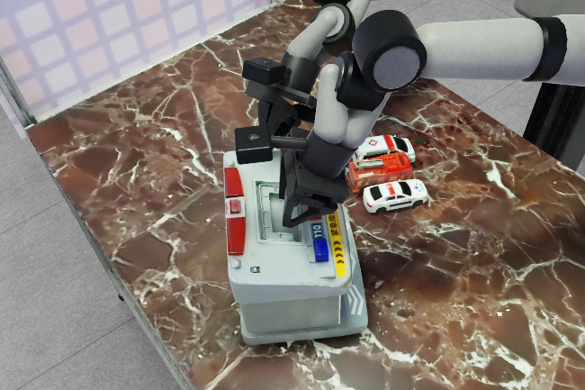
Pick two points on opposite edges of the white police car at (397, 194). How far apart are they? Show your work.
Physical size ≈ 10.4 cm
Edges: (363, 201), (426, 189)
Size in the image = sqrt((426 - 363)^2 + (201 - 189)^2) = 64 px
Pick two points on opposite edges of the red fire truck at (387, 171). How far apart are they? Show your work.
Physical size ≈ 10.4 cm
Edges: (348, 180), (411, 166)
Size in the image = sqrt((411 - 348)^2 + (180 - 166)^2) = 65 px
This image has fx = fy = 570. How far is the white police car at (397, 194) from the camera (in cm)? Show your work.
Depth = focal length * physical size / size in the image = 570 * 10.4 / 64 = 92.6 cm
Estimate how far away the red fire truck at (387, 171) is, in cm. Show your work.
Depth = focal length * physical size / size in the image = 570 * 10.4 / 65 = 91.2 cm
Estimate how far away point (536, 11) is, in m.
0.957
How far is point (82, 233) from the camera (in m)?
1.988
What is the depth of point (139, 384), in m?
1.637
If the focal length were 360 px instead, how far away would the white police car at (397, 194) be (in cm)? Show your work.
Depth = focal length * physical size / size in the image = 360 * 10.4 / 64 = 58.5 cm
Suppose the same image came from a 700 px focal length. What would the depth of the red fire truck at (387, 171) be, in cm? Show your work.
Depth = focal length * physical size / size in the image = 700 * 10.4 / 65 = 112.0 cm
